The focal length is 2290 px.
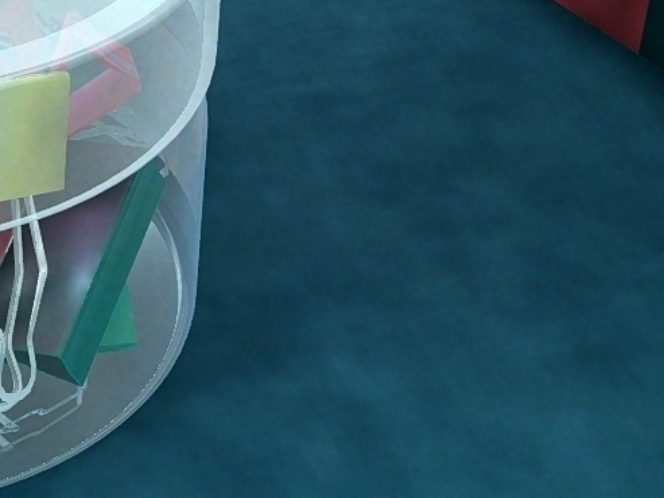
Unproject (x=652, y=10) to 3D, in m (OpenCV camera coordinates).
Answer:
(0.056, -0.042, 0.403)

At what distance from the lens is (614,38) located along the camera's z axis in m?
0.41

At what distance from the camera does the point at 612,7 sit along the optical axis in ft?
1.35

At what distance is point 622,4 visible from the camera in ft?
1.34

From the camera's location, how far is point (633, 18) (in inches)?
16.02

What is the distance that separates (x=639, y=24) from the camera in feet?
1.33

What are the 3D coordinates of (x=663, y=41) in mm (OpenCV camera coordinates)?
(58, -37, 403)

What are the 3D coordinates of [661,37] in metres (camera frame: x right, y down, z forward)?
(0.058, -0.037, 0.403)

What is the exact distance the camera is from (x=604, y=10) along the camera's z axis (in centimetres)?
41.2

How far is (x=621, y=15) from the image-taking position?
40.9 cm

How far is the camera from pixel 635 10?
40.6cm

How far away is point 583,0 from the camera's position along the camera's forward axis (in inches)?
16.36
